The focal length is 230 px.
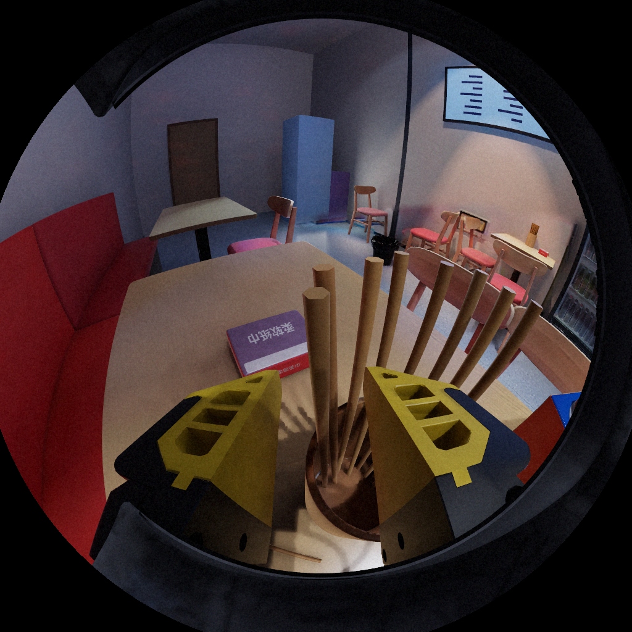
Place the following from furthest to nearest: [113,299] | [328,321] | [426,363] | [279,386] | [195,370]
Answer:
[113,299] → [426,363] → [195,370] → [279,386] → [328,321]

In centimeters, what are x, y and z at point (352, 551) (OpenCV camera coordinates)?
(3.6, 23.0, 14.0)

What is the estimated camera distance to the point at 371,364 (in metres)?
0.348

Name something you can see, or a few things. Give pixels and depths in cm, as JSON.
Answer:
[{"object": "chopsticks", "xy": [515, 336], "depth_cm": 8.0}, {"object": "chair", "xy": [284, 205], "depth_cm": 150.6}]

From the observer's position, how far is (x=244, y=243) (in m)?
1.616

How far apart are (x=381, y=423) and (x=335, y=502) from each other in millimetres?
188

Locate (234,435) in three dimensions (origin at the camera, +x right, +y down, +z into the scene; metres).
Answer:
(-0.019, 0.028, 0.047)

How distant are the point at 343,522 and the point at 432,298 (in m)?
0.121

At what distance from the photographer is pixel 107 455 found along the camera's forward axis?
0.177 metres

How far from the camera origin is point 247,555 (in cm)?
3.7

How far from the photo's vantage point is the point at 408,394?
72 millimetres

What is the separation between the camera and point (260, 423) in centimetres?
6.5

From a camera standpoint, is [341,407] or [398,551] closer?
[398,551]

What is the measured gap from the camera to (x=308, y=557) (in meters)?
0.132

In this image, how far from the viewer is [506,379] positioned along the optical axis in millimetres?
1179

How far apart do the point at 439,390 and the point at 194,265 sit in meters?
0.706

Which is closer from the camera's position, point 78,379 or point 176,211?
point 78,379

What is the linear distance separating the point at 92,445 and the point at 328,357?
0.826 meters
